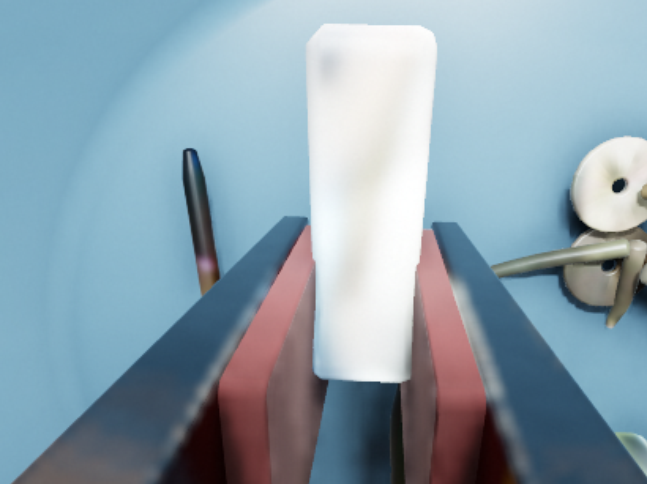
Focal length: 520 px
- Could you figure out which of the small white block at 365,327 and the yellow handled screwdriver at 202,218 is farther away?
- the yellow handled screwdriver
